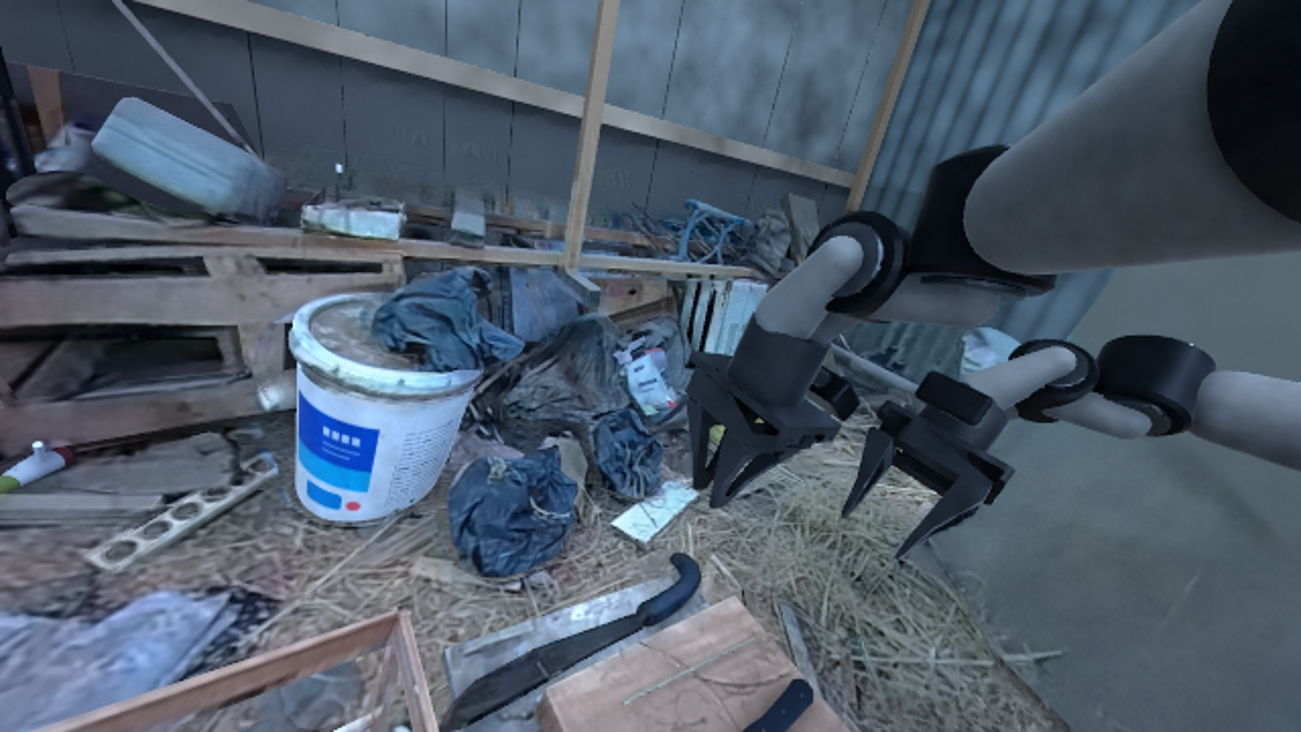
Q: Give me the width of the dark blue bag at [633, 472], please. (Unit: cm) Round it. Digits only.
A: 17
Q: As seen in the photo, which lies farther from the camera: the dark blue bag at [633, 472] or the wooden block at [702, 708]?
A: dark blue bag
